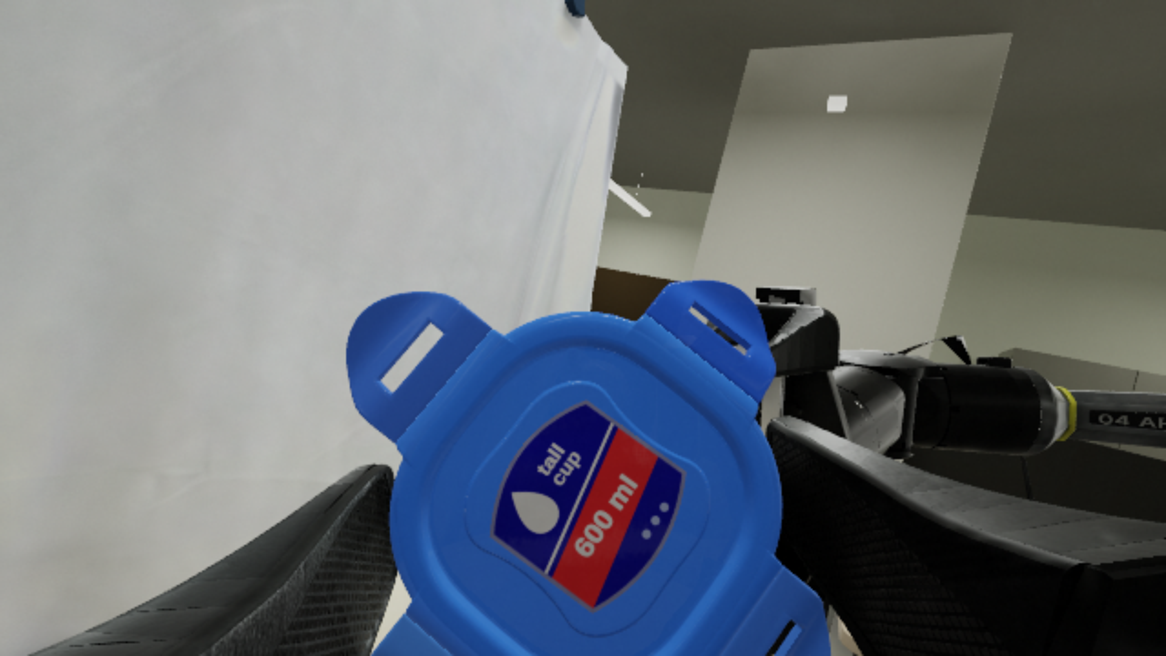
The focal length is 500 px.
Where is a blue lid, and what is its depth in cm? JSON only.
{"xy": [525, 489], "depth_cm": 11.0}
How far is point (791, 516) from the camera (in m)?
0.110
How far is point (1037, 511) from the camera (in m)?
0.067
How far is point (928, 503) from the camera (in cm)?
7.3
